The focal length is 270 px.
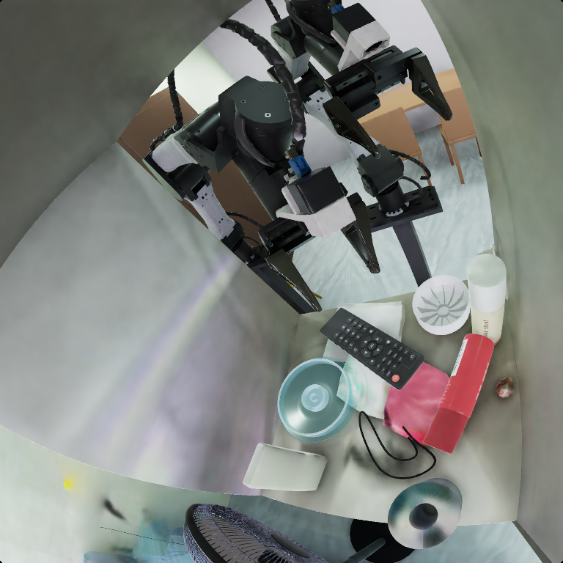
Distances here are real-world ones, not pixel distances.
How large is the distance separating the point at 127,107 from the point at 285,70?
0.408 ft

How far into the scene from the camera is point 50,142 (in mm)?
90

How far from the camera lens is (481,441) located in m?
0.18

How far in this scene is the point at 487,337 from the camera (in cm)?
21.1

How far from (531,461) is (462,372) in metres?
0.11

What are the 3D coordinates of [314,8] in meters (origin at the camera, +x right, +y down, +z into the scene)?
(0.034, -0.288, 0.184)

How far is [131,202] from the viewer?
240 mm

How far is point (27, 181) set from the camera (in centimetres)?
9.5

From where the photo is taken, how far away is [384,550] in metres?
0.82

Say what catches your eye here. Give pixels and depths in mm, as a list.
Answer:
- translucent teal lid [321,376]: 341 mm
- red cylinder [468,384]: 198 mm
- white slab [300,467]: 230 mm
- white translucent round cap [451,306]: 281 mm
- black remote control [355,330]: 330 mm

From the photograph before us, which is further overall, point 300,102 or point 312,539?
point 312,539

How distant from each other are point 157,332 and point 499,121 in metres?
0.31

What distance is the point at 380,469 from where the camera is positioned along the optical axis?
0.22 m

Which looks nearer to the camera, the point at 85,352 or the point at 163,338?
the point at 85,352

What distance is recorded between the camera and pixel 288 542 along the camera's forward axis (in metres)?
0.42

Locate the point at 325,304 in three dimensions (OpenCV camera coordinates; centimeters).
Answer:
(36.1, 18.8, 220.1)

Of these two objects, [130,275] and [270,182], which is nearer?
[130,275]

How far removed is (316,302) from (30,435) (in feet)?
0.94
